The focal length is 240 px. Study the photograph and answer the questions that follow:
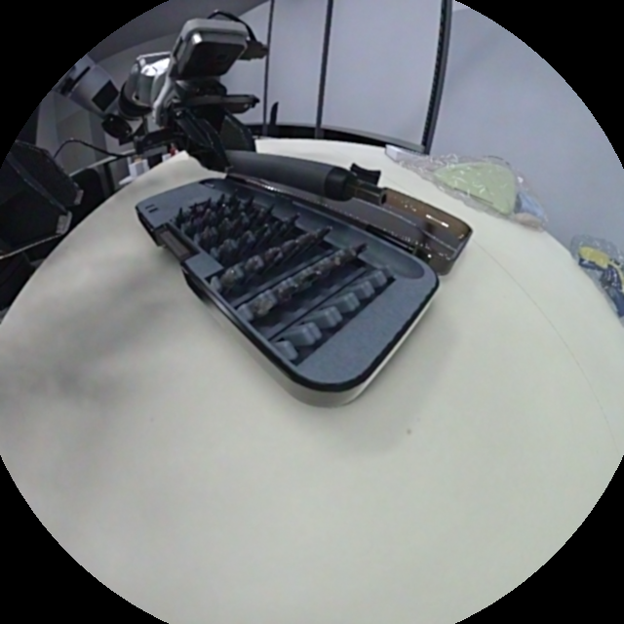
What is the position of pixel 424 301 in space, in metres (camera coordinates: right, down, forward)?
(0.040, -0.004, 0.077)

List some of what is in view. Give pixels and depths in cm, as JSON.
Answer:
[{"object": "dark grey electric screwdriver", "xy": [292, 173], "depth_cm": 9.9}, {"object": "clear plastic bag", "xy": [457, 178], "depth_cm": 27.4}]

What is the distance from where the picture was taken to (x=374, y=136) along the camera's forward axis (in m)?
1.024

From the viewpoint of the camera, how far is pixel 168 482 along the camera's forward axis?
4.4cm

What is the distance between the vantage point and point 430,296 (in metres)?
0.079

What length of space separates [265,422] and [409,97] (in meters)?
1.266

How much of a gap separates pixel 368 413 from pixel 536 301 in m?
0.160

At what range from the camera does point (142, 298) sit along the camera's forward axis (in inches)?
3.59

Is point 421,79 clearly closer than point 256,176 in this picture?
No

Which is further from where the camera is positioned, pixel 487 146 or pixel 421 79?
pixel 421 79

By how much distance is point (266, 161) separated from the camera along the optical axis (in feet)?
0.352

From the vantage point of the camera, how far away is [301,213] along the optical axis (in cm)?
12.8

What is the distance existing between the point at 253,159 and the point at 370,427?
141mm

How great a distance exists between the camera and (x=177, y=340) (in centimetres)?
7.8

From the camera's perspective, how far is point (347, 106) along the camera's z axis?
117.4 cm

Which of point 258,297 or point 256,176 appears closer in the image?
point 258,297

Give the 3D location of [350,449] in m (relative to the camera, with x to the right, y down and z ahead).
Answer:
(0.011, 0.038, 0.057)

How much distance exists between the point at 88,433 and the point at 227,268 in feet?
0.273
